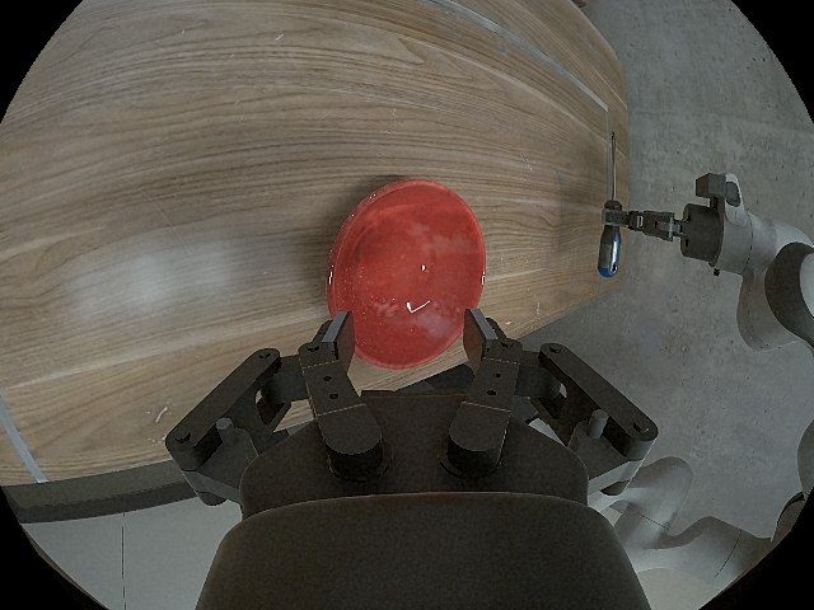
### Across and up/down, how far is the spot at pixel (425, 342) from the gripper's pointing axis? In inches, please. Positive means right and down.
(0.7, 2.9)

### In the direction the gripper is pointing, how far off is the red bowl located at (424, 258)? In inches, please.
6.7

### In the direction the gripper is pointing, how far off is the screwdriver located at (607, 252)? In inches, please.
8.7

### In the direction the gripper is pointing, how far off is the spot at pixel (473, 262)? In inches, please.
6.0

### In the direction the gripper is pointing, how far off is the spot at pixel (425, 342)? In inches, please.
4.9

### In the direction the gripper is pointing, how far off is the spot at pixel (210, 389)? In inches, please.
1.7

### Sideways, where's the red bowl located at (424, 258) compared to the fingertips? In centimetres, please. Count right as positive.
1.8

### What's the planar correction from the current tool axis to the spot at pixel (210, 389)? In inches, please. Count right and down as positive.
(-6.7, 3.2)

